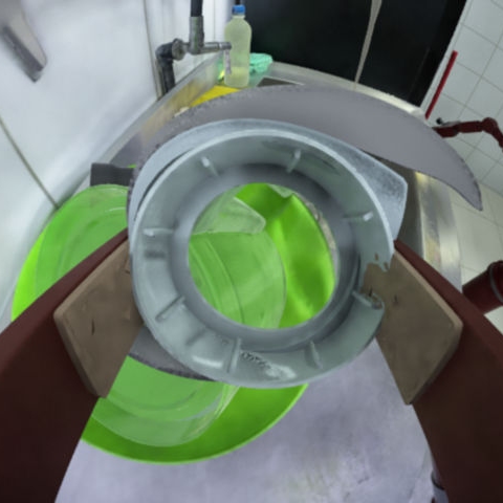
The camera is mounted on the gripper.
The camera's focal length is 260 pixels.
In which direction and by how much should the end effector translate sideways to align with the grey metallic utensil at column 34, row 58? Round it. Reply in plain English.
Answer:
The left/right displacement of the grey metallic utensil at column 34, row 58 relative to the tool tip is 0.24 m left.
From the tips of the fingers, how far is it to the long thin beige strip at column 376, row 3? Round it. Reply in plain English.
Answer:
The distance separating the long thin beige strip at column 376, row 3 from the fingertips is 0.45 m.
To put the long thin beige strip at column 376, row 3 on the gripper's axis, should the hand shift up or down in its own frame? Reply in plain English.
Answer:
In the gripper's frame, pointing straight at the long thin beige strip at column 376, row 3 requires the gripper to move up.
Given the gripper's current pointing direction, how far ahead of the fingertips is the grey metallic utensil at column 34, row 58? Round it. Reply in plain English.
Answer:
The axial distance from the jaws to the grey metallic utensil at column 34, row 58 is 0.16 m.
